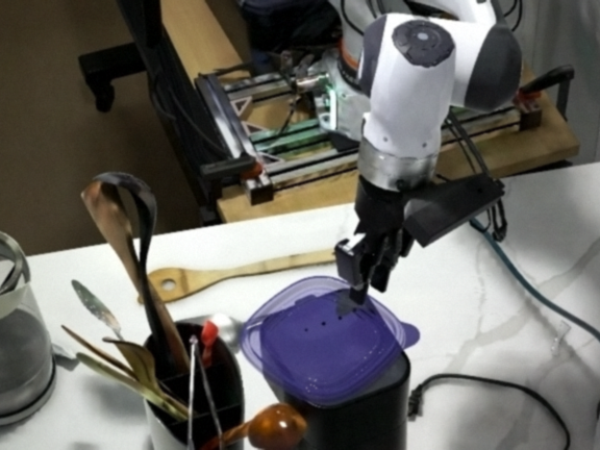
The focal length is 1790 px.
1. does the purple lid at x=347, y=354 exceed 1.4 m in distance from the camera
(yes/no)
yes
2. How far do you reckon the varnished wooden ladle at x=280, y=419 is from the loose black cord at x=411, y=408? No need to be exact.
0.3 m
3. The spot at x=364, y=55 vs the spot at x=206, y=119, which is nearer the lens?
the spot at x=364, y=55
